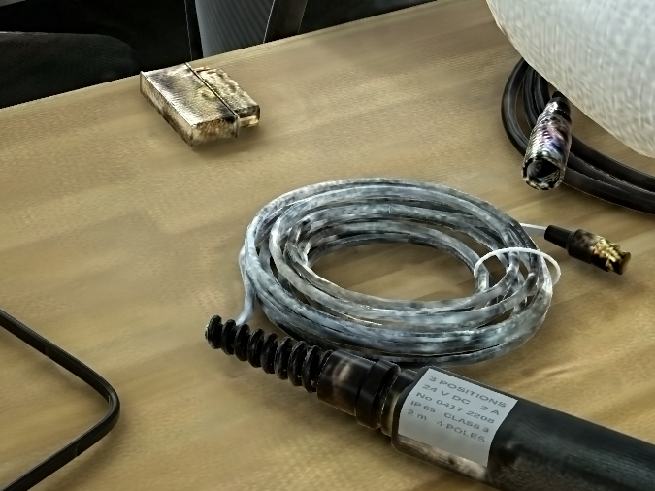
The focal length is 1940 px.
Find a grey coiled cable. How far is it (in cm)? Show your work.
Pixel: (456, 329)
Edges: (244, 241), (550, 302)
Apparent size = sqrt((550 - 244)^2 + (302 - 241)^2) = 312 px
Physical size: about 14.6 cm
Depth = focal length * physical size / apparent size = 1940 * 14.6 / 312 = 90.8 cm
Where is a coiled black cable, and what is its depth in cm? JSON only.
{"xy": [551, 135], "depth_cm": 101.2}
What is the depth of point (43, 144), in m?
1.003
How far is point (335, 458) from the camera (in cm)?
82.7
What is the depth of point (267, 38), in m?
1.153
